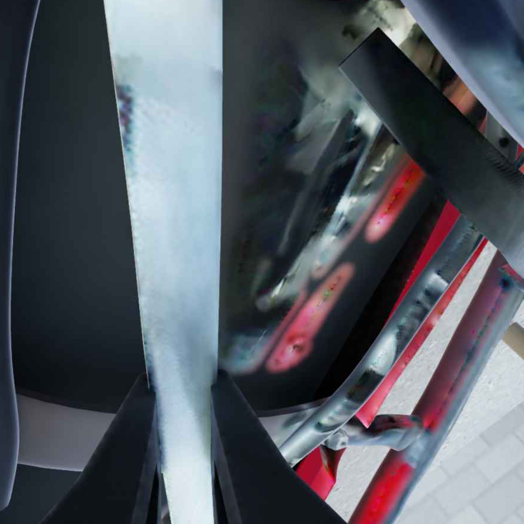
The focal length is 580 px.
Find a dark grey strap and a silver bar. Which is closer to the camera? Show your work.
Dark grey strap: pixel (494, 189), depth: about 19.1 cm
Silver bar: pixel (165, 175), depth: about 7.5 cm
Comparison: 7.5 < 19.1
Answer: silver bar
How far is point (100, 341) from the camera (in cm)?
25.8
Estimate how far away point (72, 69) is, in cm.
20.1
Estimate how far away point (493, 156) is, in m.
0.189
